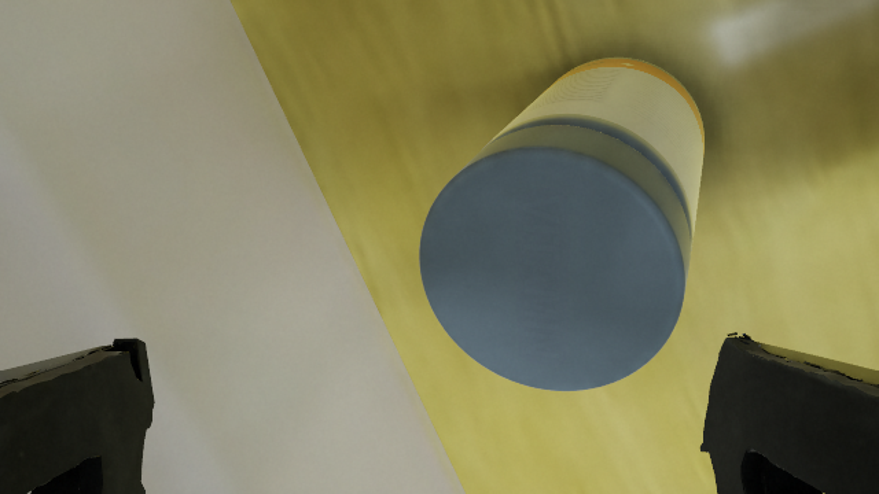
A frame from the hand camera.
<question>How far is the vitamin jar lid from my fingertips?</question>
<answer>From the fingertips, the distance to the vitamin jar lid comes to 53 mm.</answer>
<question>you're the gripper. is pixel [841, 159] less than 210 mm from your fingertips?</question>
<answer>yes</answer>
<question>how far do the fingers have to go forward to get to pixel [800, 306]</question>
<answer>Along the tool axis, pixel [800, 306] sits beyond the tool tip by 120 mm.</answer>
<question>What's the fingertip-to-target distance if the target is pixel [297, 96]?</question>
<answer>From the end effector fingertips to pixel [297, 96] it is 186 mm.</answer>
<question>Sideways adjustment for pixel [800, 306]?</question>
<answer>Laterally, pixel [800, 306] lies away from the gripper tips by 111 mm to the right.</answer>
